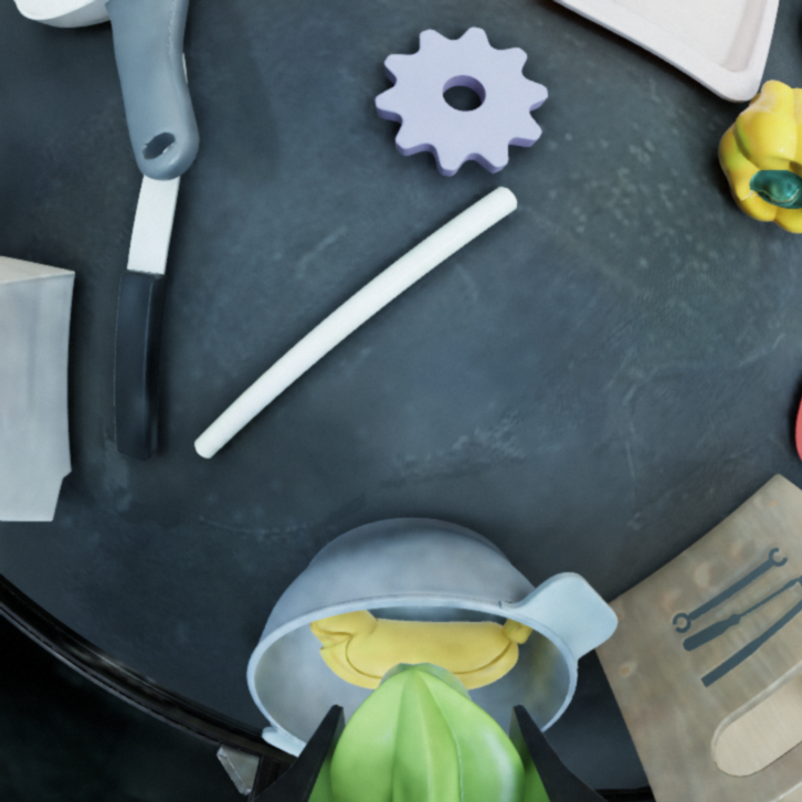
(1) Based on the hand-eye camera, up or down to aim at the black utensil at column 133, row 297?
Solution: up
(2) Left or right of the claw is the white rod at column 359, row 304?
Solution: left
(3) Wrist camera view: which way, up or down, to aim the gripper at the white rod at column 359, row 304?
Solution: up
